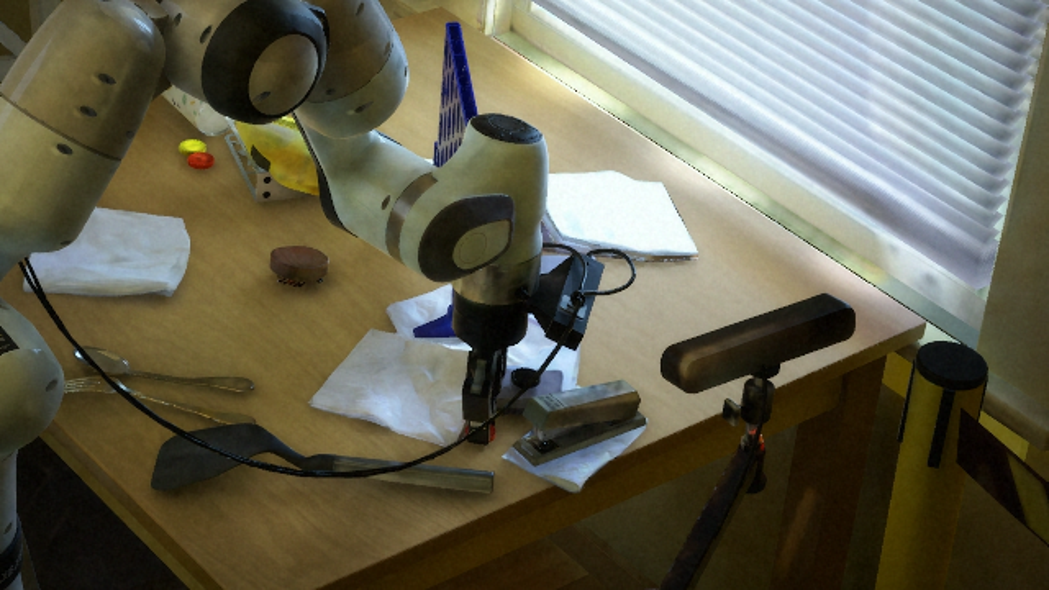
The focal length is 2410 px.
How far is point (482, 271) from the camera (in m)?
2.312
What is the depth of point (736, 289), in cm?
274.2
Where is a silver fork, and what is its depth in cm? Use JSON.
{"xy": [222, 418], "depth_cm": 244.9}
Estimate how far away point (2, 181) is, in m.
1.833
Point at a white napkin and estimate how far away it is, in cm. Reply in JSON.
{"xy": [595, 456], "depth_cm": 244.7}
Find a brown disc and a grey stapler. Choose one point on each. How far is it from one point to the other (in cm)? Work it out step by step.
Brown disc: at (310, 261), depth ≈ 267.1 cm
Grey stapler: at (561, 412), depth ≈ 242.0 cm
Gap in the image plane ≈ 31.5 cm
Depth gap = 267.1 - 242.0 = 25.1 cm
Total distance = √(gap in the image plane² + depth gap²) = √(31.5² + 25.1²) = 40.3 cm
